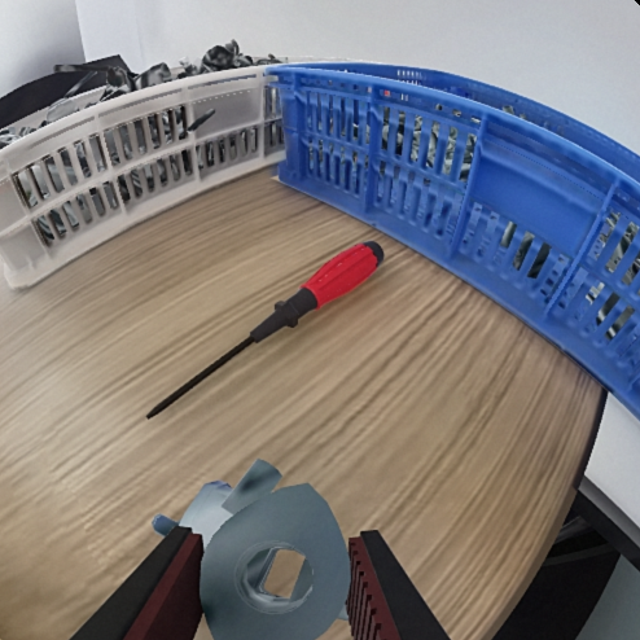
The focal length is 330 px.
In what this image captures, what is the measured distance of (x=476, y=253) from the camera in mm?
250

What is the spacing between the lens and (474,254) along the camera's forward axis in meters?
0.251

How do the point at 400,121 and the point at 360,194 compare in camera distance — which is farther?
the point at 400,121

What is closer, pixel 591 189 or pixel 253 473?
pixel 253 473

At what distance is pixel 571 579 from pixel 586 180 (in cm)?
70.8

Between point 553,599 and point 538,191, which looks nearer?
point 538,191

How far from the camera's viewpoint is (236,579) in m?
0.061

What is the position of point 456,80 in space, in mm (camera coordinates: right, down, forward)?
(255, -437, 463)

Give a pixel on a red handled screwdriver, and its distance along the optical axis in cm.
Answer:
(341,275), 22.3 cm

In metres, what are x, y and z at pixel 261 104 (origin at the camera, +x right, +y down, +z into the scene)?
(-0.064, -0.256, 0.331)

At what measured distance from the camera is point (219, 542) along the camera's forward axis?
0.065 meters

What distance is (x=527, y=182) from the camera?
18.2 centimetres

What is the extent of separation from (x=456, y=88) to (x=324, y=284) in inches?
21.23

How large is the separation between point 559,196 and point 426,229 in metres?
0.124

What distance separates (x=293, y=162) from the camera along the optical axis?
0.353 metres

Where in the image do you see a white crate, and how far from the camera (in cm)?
(22, 249), 23.0 cm

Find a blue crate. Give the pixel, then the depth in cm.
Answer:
[573,204], 16.4 cm

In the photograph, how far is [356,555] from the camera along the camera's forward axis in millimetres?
59

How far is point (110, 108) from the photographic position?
0.215 m

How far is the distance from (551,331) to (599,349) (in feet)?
0.146
